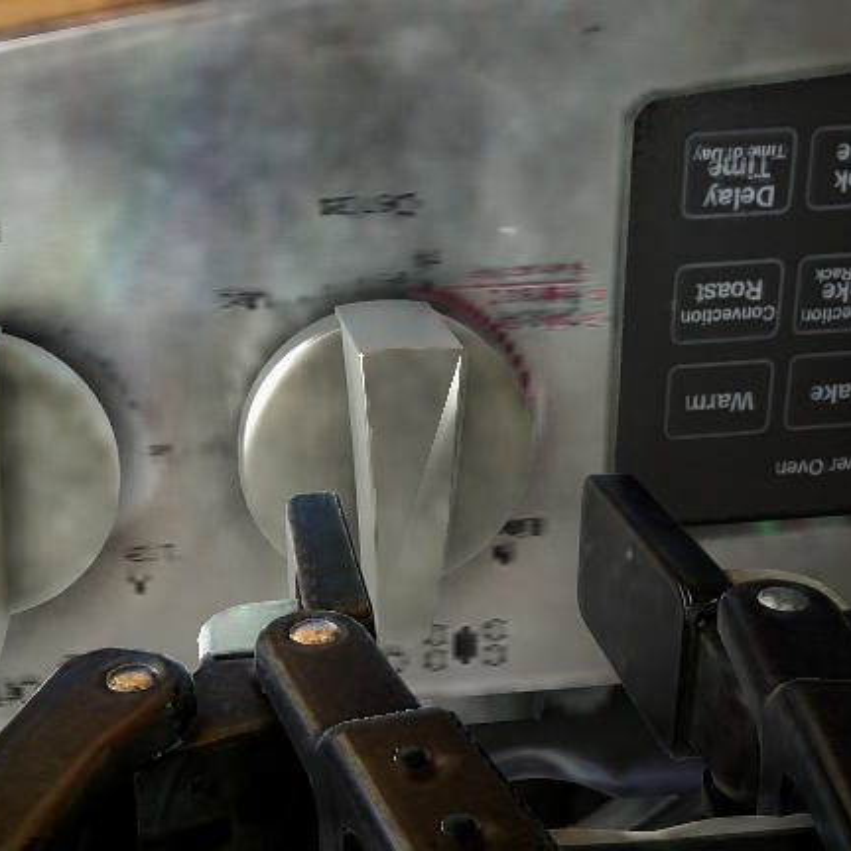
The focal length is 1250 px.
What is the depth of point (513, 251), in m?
0.22
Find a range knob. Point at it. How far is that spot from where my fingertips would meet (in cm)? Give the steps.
Where the fingertips would meet: pixel (456, 546), depth ≈ 17.4 cm
Range knob: pixel (412, 375), depth ≈ 18.8 cm
Forward = object depth − fingertip depth = 18.8 − 17.4 = 1.4 cm
Right of the fingertips ≈ -0.4 cm
Down from the fingertips ≈ -2.4 cm
Straight-line distance = √(forward² + right² + down²) = √(1.4² + (-0.4)² + (-2.4)²) = 2.8 cm
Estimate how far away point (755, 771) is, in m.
0.13
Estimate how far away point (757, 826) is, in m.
0.10
